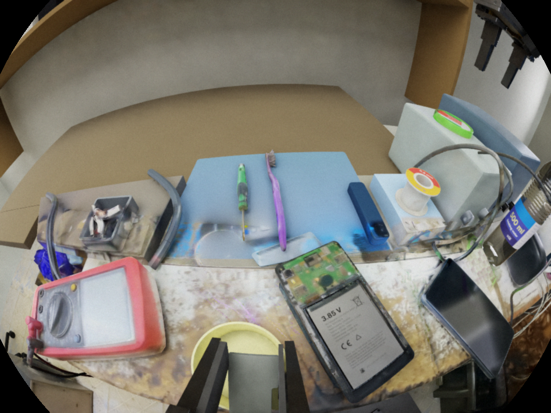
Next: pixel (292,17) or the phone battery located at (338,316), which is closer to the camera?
the phone battery located at (338,316)
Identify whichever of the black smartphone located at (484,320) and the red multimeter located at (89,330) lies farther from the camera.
the black smartphone
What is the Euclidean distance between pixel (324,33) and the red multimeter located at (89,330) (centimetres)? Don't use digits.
eighty-eight centimetres
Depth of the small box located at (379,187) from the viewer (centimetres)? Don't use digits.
twenty-six centimetres
